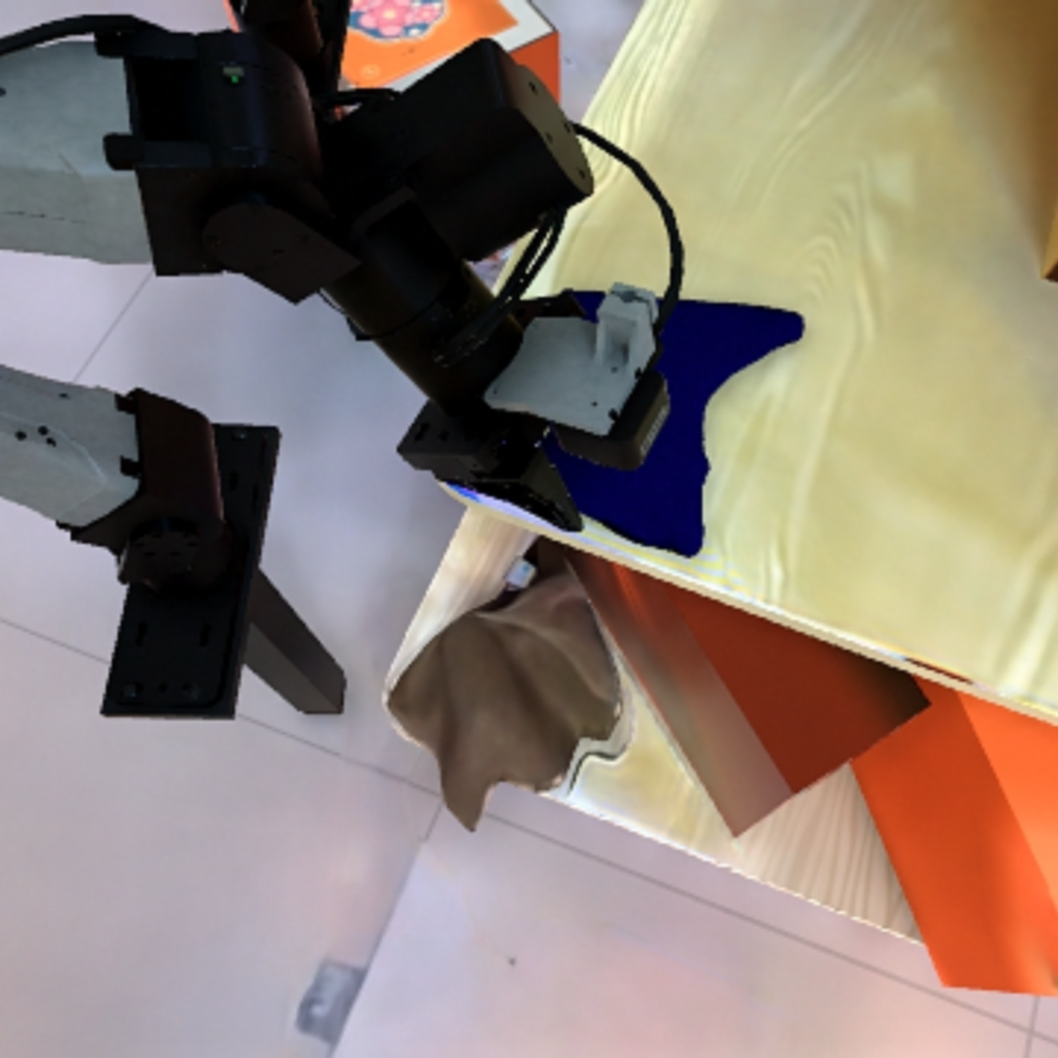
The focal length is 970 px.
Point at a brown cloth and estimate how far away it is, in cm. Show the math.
Pixel: (471, 709)
Edge pixels: (438, 765), (596, 616)
Apparent size = √((596 − 438)² + (765 − 616)²) = 217 px
Physical size ≈ 19.4 cm
Depth = focal length × physical size ÷ apparent size = 970 × 19.4 ÷ 217 = 86.7 cm
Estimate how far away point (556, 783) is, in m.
0.856
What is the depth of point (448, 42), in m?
1.082
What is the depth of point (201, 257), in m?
0.361
